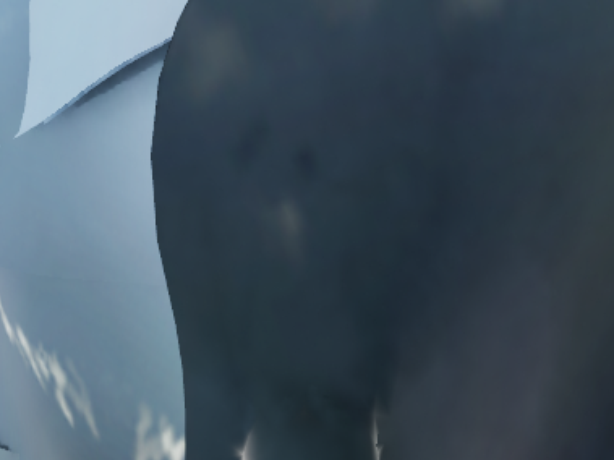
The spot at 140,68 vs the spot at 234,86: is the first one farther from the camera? yes
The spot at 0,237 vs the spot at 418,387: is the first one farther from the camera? yes
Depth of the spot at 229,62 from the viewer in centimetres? 10.1
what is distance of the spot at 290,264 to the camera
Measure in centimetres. 9.6
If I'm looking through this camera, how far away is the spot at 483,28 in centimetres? 10.9
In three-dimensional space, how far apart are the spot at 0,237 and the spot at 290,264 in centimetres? 21.9
